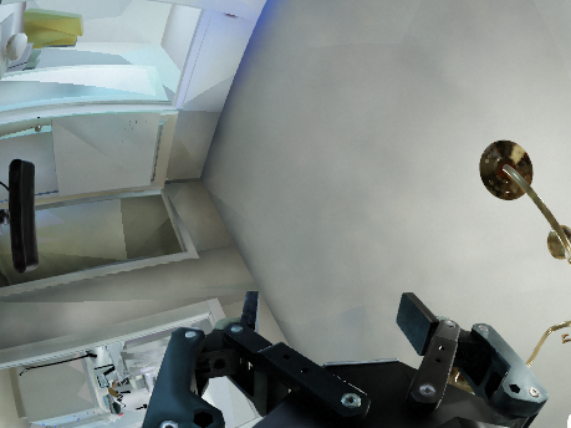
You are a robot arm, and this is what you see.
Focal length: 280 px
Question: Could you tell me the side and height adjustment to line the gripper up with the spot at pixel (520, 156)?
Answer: 11.7 inches to the right / 5.0 inches up.

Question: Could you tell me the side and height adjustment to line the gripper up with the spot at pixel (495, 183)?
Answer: 10.7 inches to the right / 3.3 inches up.

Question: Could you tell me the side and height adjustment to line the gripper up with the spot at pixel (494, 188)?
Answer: 10.8 inches to the right / 3.0 inches up.

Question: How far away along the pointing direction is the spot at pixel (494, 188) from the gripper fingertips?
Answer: 6.0 inches.

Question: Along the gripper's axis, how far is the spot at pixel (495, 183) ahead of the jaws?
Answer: 5.9 inches.

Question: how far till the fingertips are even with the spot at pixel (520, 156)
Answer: 4.9 inches.

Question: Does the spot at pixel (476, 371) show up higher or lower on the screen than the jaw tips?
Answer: Lower.

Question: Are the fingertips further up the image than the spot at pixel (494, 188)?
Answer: No.

